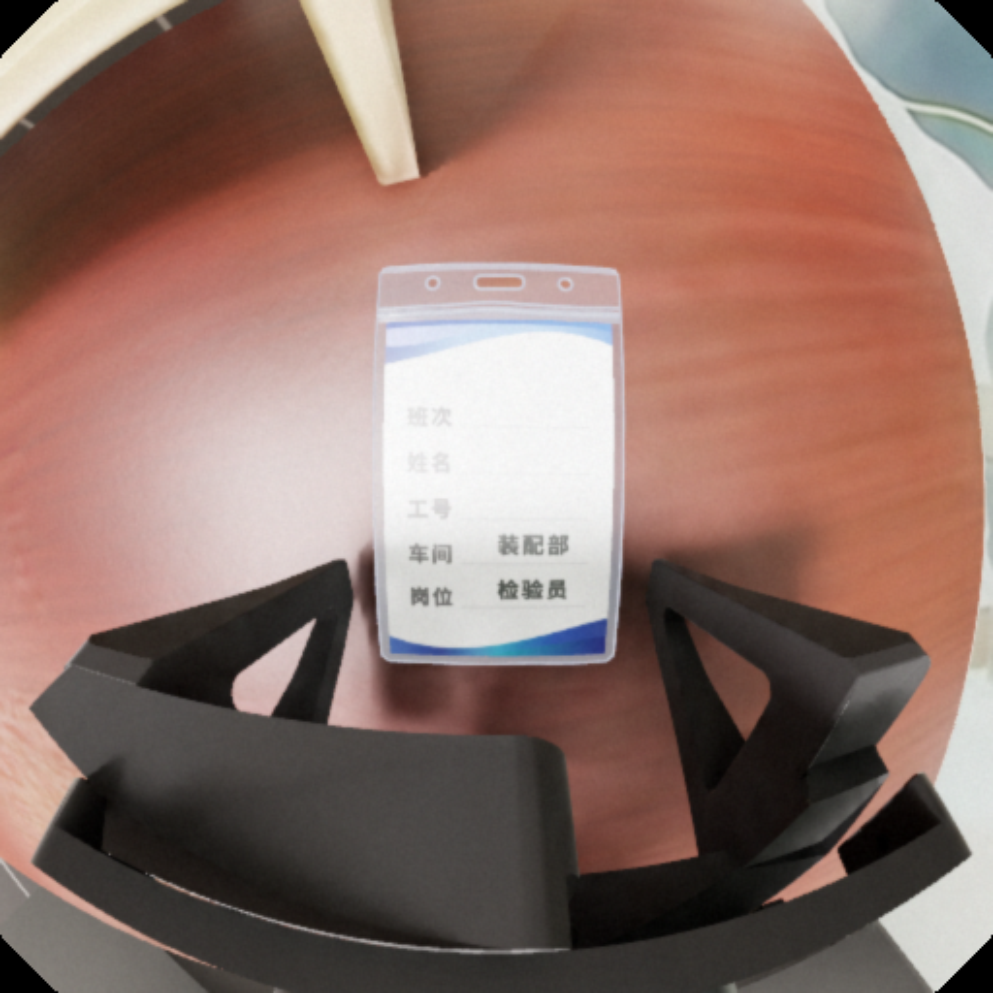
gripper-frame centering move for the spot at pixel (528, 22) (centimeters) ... 1.2 to the right, then 19.9 up
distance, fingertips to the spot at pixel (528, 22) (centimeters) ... 21.5
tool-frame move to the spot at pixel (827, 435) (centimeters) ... 11.1 to the right, then 3.8 up, then 2.1 forward
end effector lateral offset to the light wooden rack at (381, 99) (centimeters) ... 2.9 to the left
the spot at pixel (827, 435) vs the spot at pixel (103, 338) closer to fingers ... spot at pixel (827, 435)
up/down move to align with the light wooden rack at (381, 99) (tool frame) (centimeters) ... 12.7 up
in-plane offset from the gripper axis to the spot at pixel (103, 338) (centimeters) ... 15.3 to the left, then 7.6 up
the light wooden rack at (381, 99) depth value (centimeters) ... 8.0
